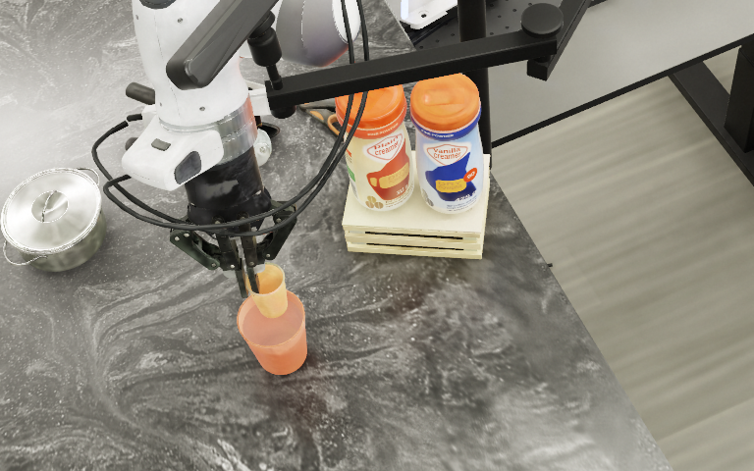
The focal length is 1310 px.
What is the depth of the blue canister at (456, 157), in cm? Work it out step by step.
Physical size ≈ 7.4 cm
Endpoints: (416, 161), (483, 156)
Size in pixels = √((483 - 416)² + (161 - 156)²) = 67 px
Depth = focal length × physical size / size in pixels = 1310 × 7.4 / 67 = 144.7 cm
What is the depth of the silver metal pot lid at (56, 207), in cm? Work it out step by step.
Physical size ≈ 12.4 cm
Endpoints: (4, 233), (99, 186)
Size in pixels = √((99 - 4)² + (233 - 186)²) = 106 px
Depth = focal length × physical size / size in pixels = 1310 × 12.4 / 106 = 153.2 cm
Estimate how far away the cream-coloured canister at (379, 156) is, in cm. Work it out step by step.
Physical size ≈ 7.4 cm
Endpoints: (345, 160), (412, 153)
Size in pixels = √((412 - 345)² + (160 - 153)²) = 67 px
Depth = focal length × physical size / size in pixels = 1310 × 7.4 / 67 = 144.7 cm
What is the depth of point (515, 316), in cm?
148.3
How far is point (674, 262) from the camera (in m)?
2.638
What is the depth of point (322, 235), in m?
1.571
